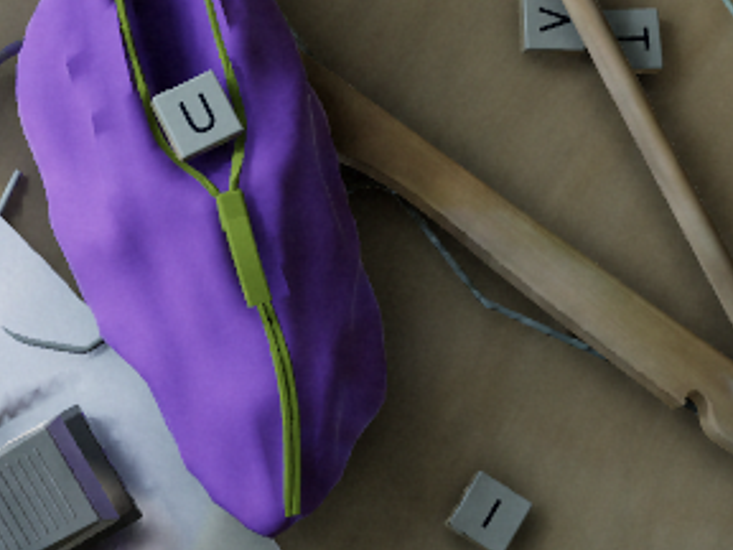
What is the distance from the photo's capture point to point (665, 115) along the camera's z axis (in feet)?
2.353

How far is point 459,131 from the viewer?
2.303ft

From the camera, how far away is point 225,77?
63.9 cm

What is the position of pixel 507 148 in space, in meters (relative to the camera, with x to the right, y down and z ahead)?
(0.043, -0.038, 0.704)

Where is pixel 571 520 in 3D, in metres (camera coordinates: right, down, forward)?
(0.061, 0.073, 0.688)

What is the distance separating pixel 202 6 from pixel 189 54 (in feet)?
0.058

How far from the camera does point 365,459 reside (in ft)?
2.223

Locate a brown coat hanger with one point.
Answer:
(632,334)

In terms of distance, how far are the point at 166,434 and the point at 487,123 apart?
0.137m

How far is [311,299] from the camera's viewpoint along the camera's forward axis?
639 mm

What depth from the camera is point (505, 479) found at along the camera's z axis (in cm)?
68.6

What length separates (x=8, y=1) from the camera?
67.9cm

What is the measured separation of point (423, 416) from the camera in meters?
0.684

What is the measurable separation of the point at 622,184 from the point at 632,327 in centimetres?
5.0

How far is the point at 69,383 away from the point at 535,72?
172 mm
